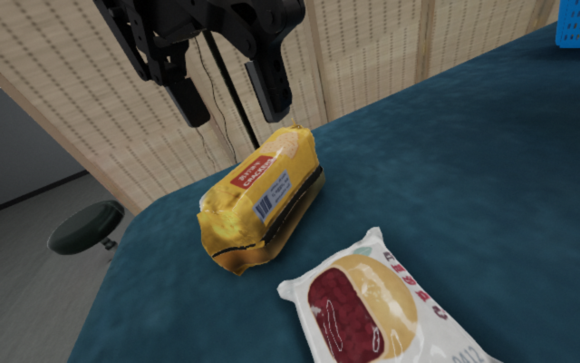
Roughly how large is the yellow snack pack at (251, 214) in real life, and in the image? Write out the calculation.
Physical size: about 13.5 cm
Opposite edges: (208, 253), (317, 157)
Apparent size = sqrt((317 - 208)^2 + (253 - 157)^2) = 145 px
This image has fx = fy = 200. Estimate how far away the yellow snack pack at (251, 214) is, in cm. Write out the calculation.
Depth = focal length * physical size / apparent size = 200 * 13.5 / 145 = 18.6 cm
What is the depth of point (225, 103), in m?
0.836
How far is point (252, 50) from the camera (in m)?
0.103
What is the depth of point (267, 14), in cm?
8.7
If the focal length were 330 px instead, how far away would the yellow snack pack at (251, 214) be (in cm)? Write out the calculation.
Depth = focal length * physical size / apparent size = 330 * 13.5 / 145 = 30.7 cm
